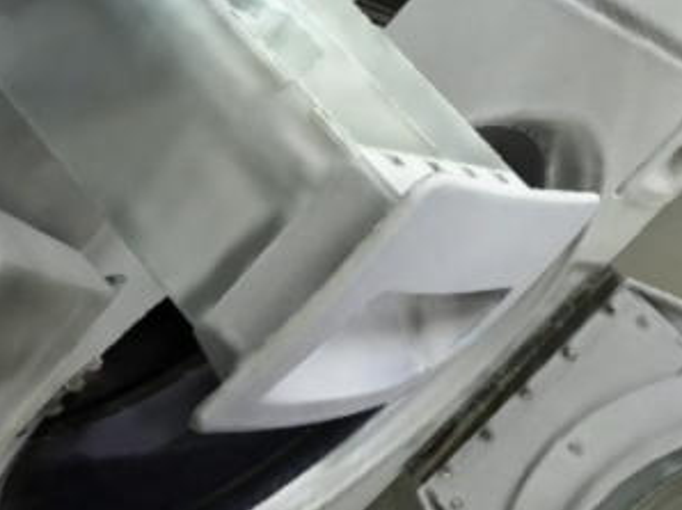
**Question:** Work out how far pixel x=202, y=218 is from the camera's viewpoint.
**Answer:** Roughly 36.2 cm.

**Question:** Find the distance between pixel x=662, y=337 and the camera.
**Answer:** Roughly 113.7 cm.

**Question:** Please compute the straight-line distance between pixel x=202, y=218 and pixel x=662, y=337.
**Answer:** Roughly 83.4 cm.

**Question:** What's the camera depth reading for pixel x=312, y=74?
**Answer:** Roughly 41.3 cm.

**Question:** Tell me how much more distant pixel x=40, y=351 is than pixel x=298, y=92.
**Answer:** Roughly 14.0 cm.

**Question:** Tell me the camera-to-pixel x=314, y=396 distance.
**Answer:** Roughly 38.5 cm.

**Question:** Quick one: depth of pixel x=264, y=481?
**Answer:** Roughly 110.0 cm.

